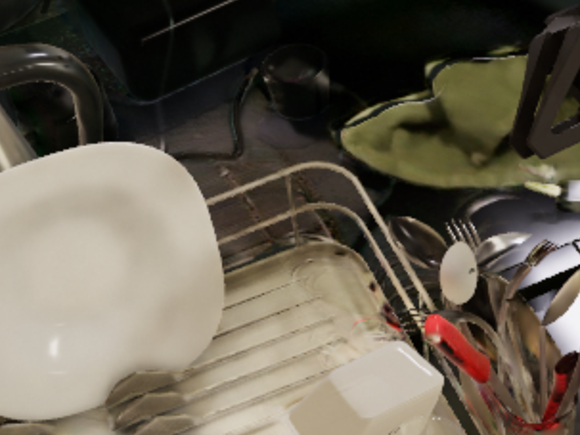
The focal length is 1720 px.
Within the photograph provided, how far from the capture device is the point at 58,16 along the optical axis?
183.6cm

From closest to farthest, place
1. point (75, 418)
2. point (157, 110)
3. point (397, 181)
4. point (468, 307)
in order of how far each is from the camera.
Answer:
point (468, 307), point (75, 418), point (397, 181), point (157, 110)

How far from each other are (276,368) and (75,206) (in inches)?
8.44

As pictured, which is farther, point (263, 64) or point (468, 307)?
point (263, 64)

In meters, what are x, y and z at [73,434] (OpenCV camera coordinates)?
(-0.173, 0.173, 1.381)

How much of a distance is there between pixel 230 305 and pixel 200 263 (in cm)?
8.8

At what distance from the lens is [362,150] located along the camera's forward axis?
1.59 metres

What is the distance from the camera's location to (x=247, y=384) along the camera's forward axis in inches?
54.94

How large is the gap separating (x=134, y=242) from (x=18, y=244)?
9.2cm

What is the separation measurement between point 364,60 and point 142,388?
47.2 cm

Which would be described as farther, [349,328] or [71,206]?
[349,328]

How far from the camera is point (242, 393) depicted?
4.559 feet

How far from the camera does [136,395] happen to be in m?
1.40

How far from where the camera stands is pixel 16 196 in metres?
1.29

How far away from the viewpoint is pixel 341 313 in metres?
1.43

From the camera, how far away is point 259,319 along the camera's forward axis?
1435mm

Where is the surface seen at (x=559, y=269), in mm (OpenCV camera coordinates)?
(231, 44, 1470)
